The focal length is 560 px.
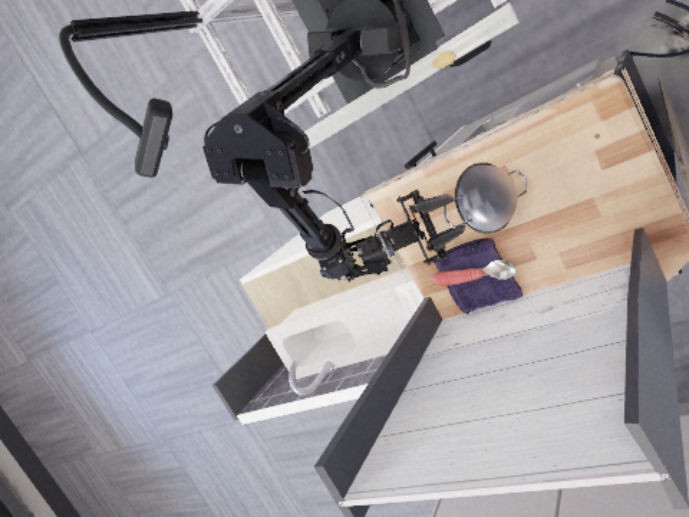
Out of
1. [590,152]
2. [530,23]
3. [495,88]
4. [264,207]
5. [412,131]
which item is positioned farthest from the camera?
[264,207]

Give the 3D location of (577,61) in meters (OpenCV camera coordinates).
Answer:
(0.517, -0.438, 1.248)

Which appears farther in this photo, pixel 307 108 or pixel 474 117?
pixel 307 108

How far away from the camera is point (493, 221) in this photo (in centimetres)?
73.9

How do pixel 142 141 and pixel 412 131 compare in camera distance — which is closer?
pixel 142 141

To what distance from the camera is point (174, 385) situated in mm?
2382

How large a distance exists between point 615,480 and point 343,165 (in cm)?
124.0

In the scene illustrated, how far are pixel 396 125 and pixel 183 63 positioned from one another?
2.321ft

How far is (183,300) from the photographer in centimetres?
213.3

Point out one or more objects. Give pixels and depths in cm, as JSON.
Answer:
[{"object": "purple folded towel", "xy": [488, 290], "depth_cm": 88.9}, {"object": "silver metal container", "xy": [494, 190], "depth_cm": 73.3}, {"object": "spoon", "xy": [504, 267], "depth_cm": 85.8}]

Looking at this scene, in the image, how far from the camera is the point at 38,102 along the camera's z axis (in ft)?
6.639

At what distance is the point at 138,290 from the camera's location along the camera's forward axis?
2223mm

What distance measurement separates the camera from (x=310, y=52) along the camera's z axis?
709mm

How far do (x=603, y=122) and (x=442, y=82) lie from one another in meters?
0.711

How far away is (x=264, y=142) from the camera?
49.9cm

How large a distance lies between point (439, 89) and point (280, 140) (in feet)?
3.301

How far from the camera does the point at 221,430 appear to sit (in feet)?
7.772

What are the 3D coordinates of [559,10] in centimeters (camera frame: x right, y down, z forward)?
(46.7, -53.9, 122.4)
